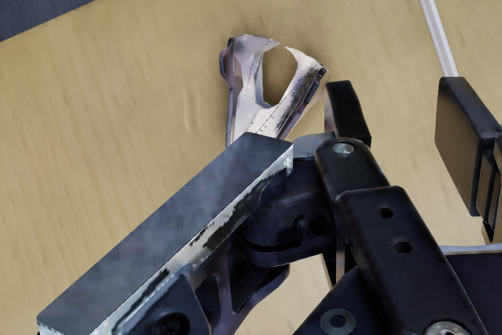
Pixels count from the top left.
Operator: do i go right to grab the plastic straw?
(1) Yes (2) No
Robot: 1
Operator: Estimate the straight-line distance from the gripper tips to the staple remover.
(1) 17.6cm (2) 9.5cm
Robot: 2
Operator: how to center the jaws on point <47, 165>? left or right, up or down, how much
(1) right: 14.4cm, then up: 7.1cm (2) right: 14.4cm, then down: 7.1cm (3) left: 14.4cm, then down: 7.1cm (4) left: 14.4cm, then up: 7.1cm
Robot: 3
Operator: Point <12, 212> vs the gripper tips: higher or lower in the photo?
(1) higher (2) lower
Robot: 2
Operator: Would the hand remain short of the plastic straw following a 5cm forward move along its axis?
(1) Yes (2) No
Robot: 1
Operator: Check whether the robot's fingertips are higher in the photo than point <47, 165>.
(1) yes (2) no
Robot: 1
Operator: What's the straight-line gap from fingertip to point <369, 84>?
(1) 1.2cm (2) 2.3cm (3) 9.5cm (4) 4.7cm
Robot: 3
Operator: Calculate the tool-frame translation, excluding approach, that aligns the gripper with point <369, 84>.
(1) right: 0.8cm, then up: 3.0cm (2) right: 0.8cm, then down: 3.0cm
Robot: 2
